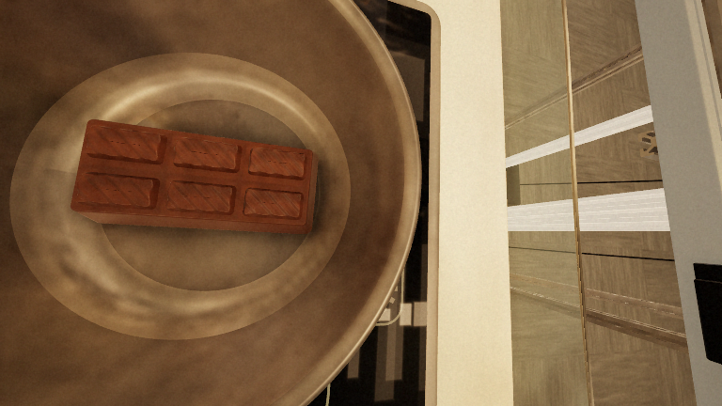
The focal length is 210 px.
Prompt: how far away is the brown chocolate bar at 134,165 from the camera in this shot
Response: Estimated at 7 cm.

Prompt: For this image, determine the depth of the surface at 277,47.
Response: About 7 cm.

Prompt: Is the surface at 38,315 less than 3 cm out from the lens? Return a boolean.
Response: false

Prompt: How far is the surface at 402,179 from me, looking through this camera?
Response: The surface at 402,179 sits about 5 cm away.

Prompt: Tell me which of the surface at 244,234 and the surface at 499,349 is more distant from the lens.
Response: Probably the surface at 499,349.

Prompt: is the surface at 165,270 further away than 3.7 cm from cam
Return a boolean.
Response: true

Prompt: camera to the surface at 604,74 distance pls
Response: It's about 39 cm away.

